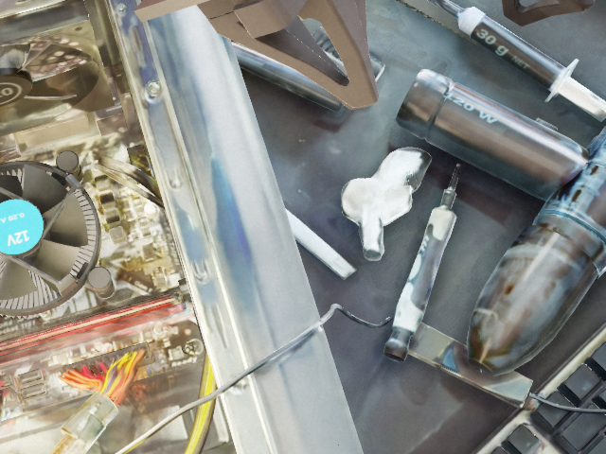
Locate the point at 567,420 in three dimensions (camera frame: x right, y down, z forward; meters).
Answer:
(0.160, 0.117, 0.773)

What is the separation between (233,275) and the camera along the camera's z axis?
0.608 meters

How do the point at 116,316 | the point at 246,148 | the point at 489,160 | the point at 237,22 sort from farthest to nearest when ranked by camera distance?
the point at 489,160 → the point at 116,316 → the point at 246,148 → the point at 237,22

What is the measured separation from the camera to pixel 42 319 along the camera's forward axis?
0.772m

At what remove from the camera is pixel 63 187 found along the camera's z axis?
0.760 m

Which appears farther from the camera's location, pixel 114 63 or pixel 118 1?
pixel 114 63

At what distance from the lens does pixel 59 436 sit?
2.502 ft

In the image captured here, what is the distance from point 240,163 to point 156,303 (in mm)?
145

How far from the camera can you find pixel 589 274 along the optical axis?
0.768 m

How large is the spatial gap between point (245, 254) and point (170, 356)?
0.583ft

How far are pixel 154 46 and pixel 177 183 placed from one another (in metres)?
0.072

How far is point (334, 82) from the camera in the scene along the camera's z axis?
57.6cm

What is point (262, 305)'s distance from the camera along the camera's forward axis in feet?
1.984

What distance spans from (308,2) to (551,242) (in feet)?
0.978

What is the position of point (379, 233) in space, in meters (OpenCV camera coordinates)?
(0.047, 0.004, 0.789)

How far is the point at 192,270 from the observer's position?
1.988 feet

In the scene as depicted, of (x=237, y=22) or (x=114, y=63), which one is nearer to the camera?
(x=237, y=22)
